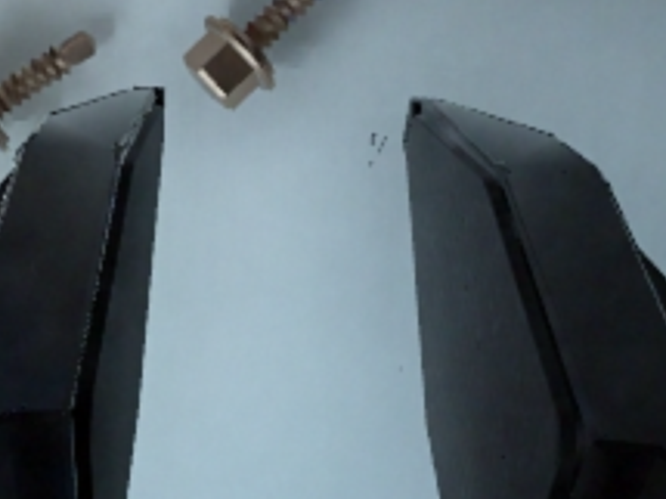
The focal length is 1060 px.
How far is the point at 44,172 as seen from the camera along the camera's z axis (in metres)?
0.072

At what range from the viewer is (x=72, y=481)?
0.059m

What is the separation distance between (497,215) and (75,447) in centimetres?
3.3

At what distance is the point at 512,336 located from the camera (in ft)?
0.229

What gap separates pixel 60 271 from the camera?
6.4cm

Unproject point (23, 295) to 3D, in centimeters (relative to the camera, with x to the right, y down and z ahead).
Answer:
(-1.9, 0.3, 6.2)

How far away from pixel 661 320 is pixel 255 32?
6.5cm

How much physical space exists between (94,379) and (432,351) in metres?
0.040

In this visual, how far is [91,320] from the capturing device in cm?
6.3

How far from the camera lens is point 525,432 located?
6.7 cm

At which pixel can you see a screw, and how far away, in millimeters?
(243, 60), 115 millimeters

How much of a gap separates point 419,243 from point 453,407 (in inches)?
0.75

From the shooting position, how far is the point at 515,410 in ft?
0.226

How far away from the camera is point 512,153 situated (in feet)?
0.268

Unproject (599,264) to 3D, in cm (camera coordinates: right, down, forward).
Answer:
(1.6, 0.1, 7.0)
